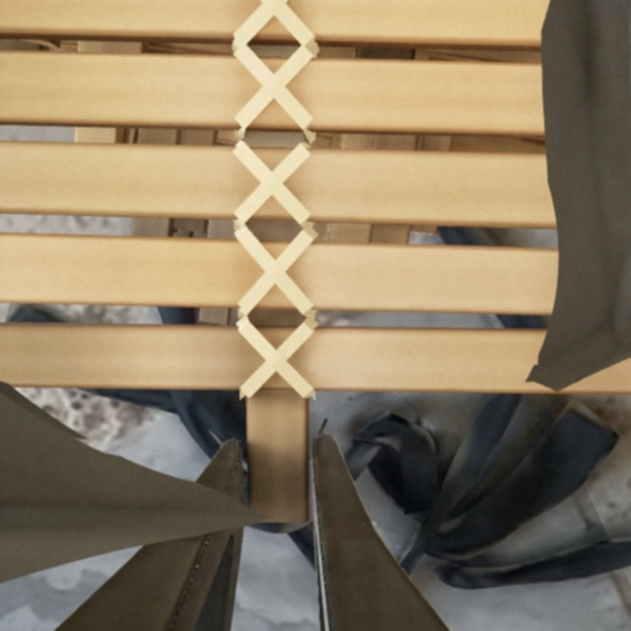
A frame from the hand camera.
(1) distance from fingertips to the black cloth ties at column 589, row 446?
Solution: about 17.7 centimetres
